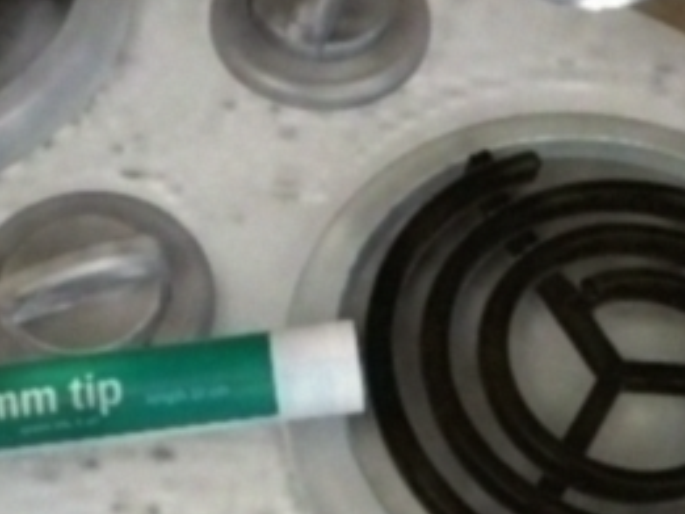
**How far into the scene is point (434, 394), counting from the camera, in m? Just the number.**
0.239

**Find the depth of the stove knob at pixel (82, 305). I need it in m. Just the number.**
0.251

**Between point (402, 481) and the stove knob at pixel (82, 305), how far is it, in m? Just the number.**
0.073

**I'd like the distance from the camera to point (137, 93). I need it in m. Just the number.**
0.293

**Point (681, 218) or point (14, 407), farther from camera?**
point (681, 218)

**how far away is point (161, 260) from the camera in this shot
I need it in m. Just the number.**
0.253

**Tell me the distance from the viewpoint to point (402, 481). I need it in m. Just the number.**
0.235

